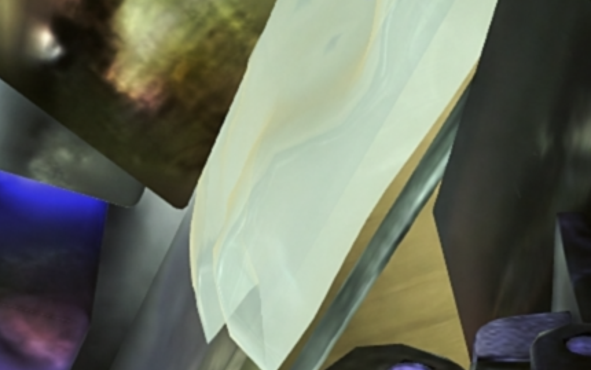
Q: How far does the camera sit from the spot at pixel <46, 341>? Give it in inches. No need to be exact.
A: Approx. 20 inches
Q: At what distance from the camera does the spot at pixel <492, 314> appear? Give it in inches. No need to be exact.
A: Approx. 8 inches
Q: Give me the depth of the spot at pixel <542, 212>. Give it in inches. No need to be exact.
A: Approx. 7 inches
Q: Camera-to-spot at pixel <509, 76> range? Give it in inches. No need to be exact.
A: Approx. 8 inches
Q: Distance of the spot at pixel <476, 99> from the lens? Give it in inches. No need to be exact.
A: Approx. 9 inches
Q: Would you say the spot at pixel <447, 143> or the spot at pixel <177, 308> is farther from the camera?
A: The spot at pixel <177, 308>
